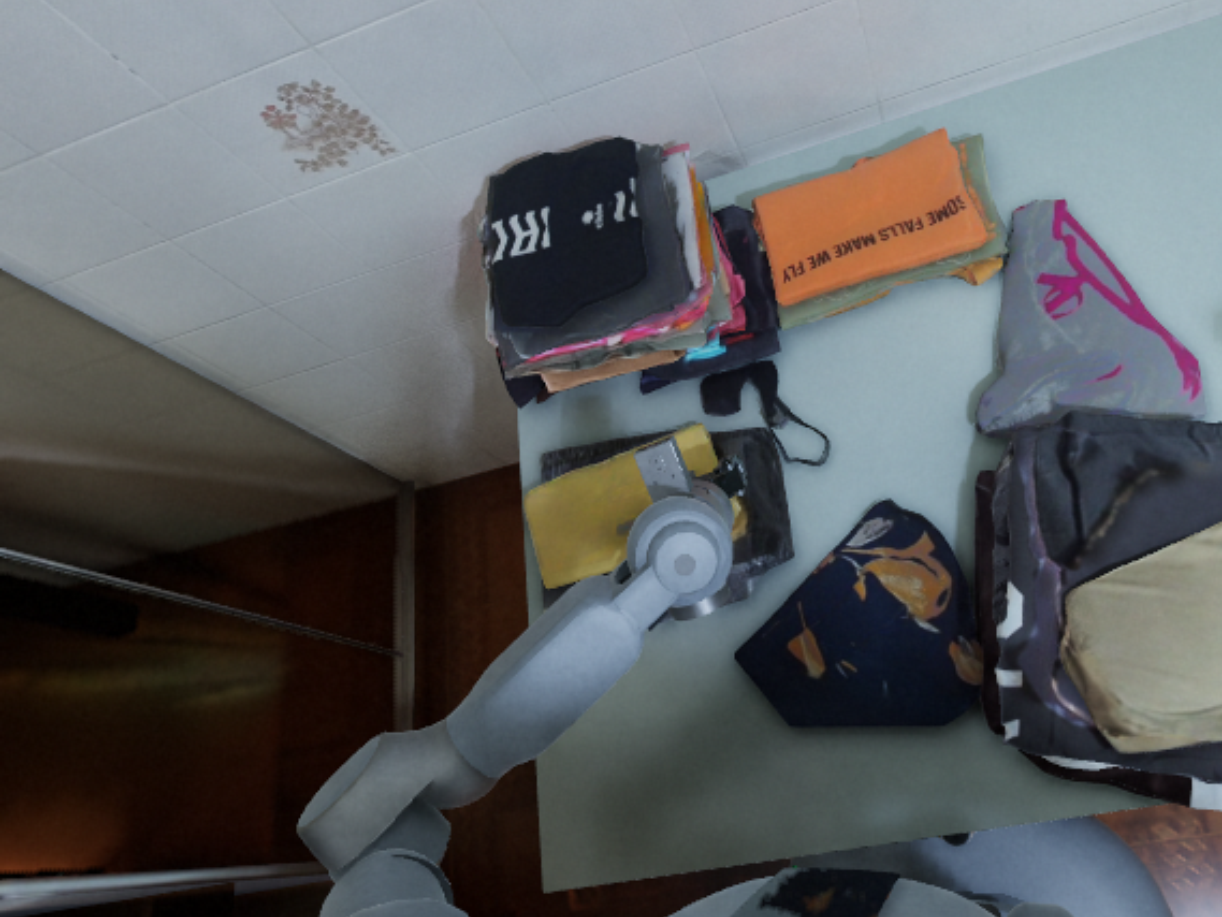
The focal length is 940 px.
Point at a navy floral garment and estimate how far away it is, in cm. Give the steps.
Pixel: (840, 664)
Edge pixels: (807, 727), (959, 567)
Apparent span = sqrt((959 - 807)^2 + (727 - 567)^2) = 221 px
True span: about 23.6 cm
Depth = focal length * true span / apparent span = 940 * 23.6 / 221 = 100.4 cm
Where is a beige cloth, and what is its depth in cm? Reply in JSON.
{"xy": [1190, 619], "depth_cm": 82.3}
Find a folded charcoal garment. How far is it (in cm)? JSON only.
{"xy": [1130, 503], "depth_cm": 90.3}
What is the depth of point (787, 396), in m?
1.177
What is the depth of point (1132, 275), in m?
1.095
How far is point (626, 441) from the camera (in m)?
1.208
